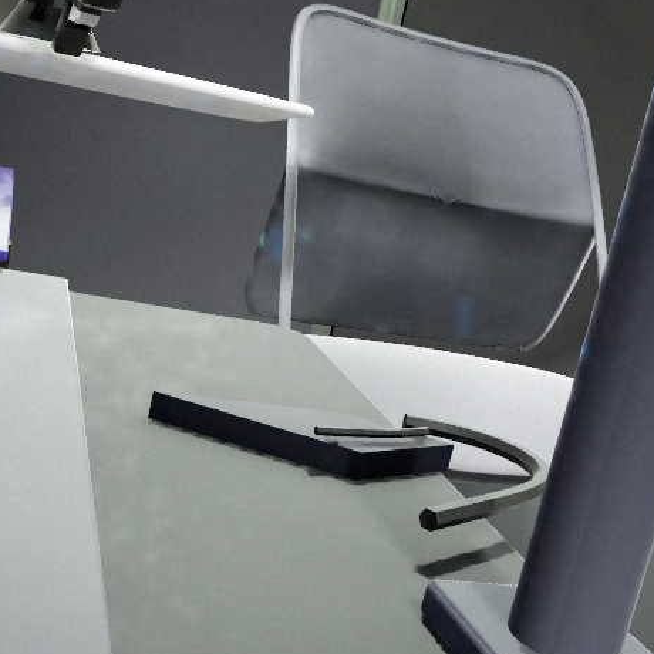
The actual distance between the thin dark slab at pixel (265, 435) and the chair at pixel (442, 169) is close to 1.10m.
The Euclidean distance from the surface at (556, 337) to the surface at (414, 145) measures 0.83m.
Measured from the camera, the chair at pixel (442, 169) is 1.51m away.
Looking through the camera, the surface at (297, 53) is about 1.42m away.
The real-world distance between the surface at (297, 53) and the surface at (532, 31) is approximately 0.78m.
